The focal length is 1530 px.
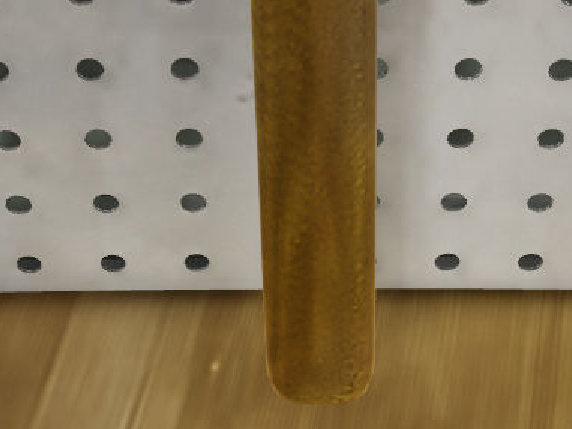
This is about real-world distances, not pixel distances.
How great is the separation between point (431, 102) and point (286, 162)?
90 millimetres

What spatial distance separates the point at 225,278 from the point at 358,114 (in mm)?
147

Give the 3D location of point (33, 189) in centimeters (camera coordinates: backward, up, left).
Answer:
(-43.8, 0.7, 7.2)

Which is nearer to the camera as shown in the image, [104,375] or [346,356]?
[346,356]

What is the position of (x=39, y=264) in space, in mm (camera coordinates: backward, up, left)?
(-474, -16, 76)

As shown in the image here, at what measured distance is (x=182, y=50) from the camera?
1.320ft

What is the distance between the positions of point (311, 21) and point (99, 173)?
5.36 inches

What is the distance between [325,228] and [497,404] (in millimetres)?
123

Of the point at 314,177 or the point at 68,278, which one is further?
the point at 68,278

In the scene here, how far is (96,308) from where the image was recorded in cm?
47.0

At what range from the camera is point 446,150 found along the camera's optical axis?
42.8 centimetres

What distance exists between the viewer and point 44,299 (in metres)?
0.472

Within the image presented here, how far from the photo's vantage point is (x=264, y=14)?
0.315 metres

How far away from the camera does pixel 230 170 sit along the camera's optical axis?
17.07 inches

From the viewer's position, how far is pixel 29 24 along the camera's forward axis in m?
0.396

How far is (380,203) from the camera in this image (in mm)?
443

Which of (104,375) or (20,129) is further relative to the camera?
(104,375)
